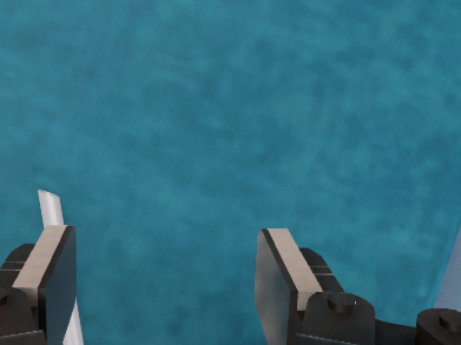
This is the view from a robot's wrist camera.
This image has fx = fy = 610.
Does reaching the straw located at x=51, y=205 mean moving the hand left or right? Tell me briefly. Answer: The straw located at x=51, y=205? left.
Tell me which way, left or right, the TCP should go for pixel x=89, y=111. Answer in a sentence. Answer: That's left.
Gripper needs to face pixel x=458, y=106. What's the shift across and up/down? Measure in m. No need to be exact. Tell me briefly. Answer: 0.16 m to the right and 0.01 m up.
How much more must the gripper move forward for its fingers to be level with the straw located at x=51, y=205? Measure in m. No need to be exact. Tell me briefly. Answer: 0.16 m more.
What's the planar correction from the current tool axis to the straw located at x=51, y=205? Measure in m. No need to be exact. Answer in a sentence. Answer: Go 0.06 m to the left and 0.04 m down.
